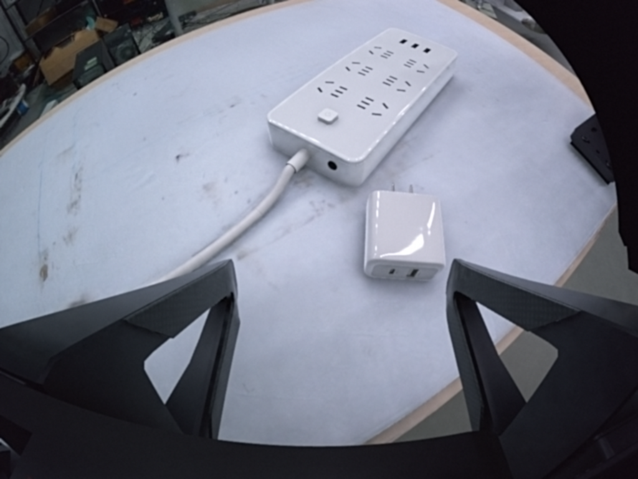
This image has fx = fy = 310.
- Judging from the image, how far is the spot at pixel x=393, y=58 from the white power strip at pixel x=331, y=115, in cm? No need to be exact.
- 11 cm
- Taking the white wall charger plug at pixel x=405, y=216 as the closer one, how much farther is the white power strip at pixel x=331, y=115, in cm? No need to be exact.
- 3 cm
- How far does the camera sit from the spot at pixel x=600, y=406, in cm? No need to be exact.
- 3 cm
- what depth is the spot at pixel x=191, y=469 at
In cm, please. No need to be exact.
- 2 cm
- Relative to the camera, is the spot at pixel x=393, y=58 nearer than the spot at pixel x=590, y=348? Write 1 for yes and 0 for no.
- 0
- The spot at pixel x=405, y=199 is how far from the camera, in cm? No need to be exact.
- 19 cm
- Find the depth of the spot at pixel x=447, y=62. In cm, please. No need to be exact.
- 26 cm
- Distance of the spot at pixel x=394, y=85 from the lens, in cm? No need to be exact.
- 24 cm
